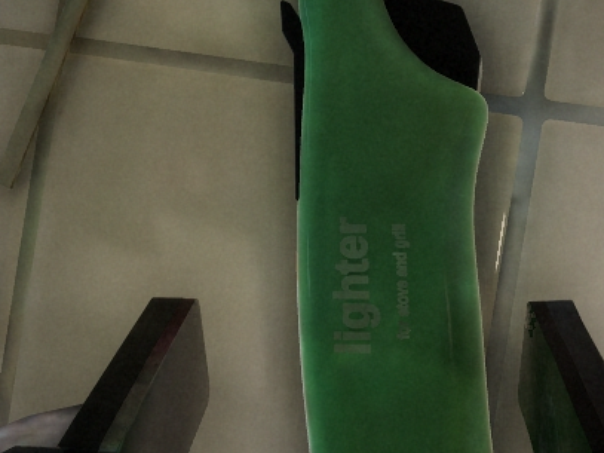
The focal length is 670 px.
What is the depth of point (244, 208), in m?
0.15
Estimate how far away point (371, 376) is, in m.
0.12
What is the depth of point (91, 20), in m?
0.16
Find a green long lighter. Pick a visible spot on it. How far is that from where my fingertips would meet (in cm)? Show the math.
Where the fingertips would meet: at (363, 333), depth ≈ 11.9 cm
Green long lighter: at (414, 446), depth ≈ 12.0 cm
Forward = object depth - fingertip depth = 12.0 - 11.9 = 0.1 cm
Right of the fingertips ≈ 0.9 cm
Down from the fingertips ≈ 2.0 cm
Total distance = √(forward² + right² + down²) = √(0.1² + 0.9² + 2.0²) = 2.2 cm
